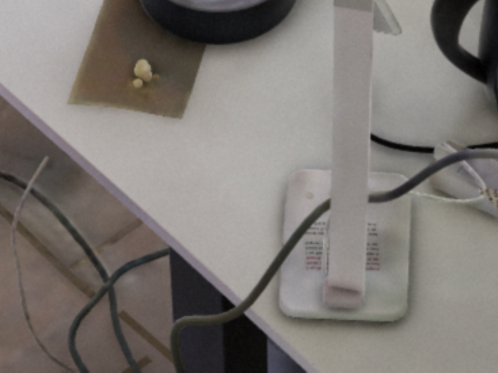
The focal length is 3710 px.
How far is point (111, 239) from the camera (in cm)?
428.9
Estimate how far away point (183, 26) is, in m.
3.484
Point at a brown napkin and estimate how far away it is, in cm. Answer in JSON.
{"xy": [105, 86], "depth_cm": 345.6}
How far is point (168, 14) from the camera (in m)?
3.482
